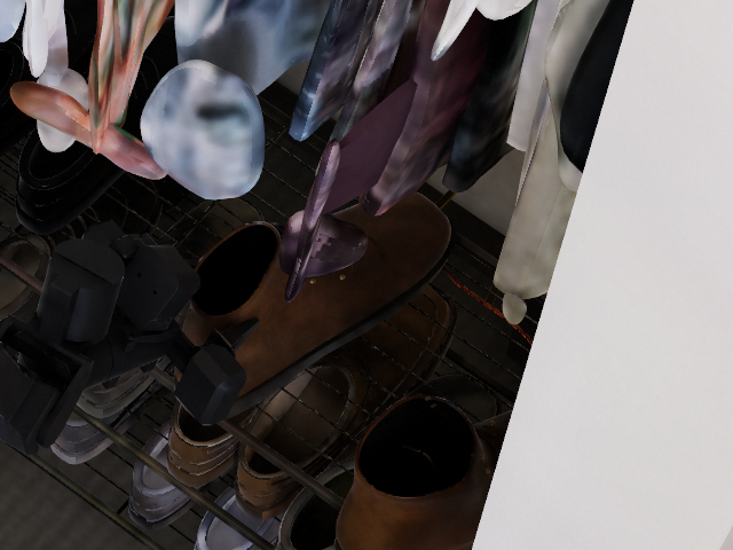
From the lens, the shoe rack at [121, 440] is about 7.4 feet away.
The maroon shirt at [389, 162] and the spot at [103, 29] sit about 0.7 feet from each other.
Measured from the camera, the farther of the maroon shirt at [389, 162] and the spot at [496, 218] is the spot at [496, 218].
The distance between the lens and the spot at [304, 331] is 6.6 feet.
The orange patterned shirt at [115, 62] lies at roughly 5.2 feet from the camera.
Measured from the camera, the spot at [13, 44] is 6.9 feet away.
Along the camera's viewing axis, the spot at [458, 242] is 7.0 feet out.
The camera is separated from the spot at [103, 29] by 5.0 feet.
